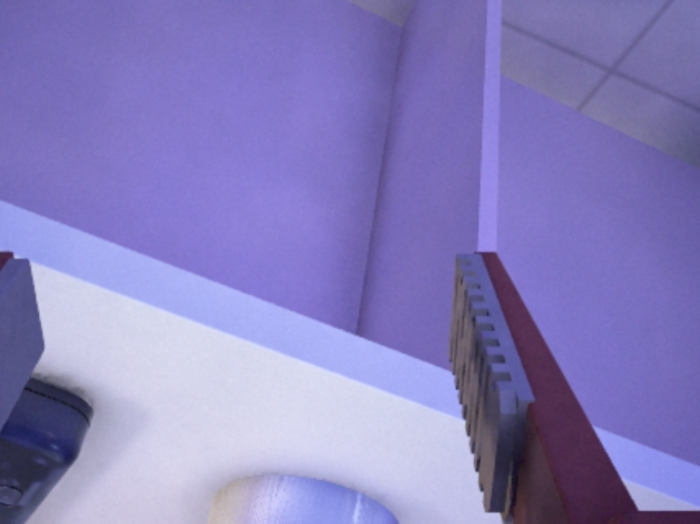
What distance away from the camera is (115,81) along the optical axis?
103.6 cm

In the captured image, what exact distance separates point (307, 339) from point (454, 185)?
56.6 centimetres

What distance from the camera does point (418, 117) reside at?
41.53 inches

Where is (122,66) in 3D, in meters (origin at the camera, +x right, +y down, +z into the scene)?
(-0.288, -0.248, 1.055)

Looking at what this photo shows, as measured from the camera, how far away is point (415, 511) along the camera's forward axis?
1.133ft

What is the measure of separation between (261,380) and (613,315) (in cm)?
99.7

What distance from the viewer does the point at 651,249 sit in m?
1.32

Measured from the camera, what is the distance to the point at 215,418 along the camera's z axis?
0.31m

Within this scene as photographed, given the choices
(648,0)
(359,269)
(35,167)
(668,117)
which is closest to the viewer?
(35,167)

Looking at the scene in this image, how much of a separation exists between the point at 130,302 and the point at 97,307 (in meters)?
0.01

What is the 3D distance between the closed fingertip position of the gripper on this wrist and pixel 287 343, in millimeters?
132

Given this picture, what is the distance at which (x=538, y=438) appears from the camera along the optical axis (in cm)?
9.8

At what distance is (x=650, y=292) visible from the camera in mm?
1260

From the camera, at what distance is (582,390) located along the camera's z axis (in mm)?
1085

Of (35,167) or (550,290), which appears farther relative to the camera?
(550,290)

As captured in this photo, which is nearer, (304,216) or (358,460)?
(358,460)

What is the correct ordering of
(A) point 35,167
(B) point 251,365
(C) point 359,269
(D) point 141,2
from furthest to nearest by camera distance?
(D) point 141,2 → (C) point 359,269 → (A) point 35,167 → (B) point 251,365

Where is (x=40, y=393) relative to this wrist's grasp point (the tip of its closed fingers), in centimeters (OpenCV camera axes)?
(-9.2, 4.0, 15.3)

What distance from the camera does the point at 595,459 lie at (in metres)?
0.09

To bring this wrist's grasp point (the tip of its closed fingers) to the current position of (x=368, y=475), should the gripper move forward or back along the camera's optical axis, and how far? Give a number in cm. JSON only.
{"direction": "forward", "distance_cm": 18.4}

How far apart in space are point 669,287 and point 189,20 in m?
0.81

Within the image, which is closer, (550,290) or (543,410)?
(543,410)

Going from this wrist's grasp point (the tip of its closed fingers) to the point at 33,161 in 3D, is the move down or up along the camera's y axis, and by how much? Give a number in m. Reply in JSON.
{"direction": "up", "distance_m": 0.118}

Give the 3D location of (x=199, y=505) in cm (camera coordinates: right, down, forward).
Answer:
(-6.7, 10.8, 37.0)

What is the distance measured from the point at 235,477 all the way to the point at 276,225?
2.260 ft

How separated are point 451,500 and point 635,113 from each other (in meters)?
1.25

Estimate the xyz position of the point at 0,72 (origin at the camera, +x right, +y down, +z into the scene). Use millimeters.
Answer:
(-406, -220, 966)
